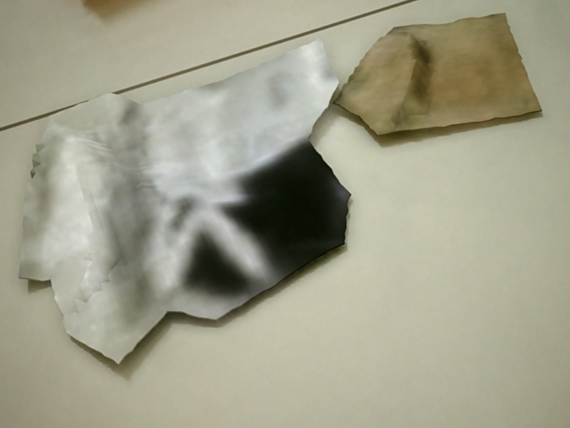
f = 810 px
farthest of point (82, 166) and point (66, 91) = Point (66, 91)
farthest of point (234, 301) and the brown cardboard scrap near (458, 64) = The brown cardboard scrap near (458, 64)
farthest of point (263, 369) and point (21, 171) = Point (21, 171)
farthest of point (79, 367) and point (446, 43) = Point (446, 43)
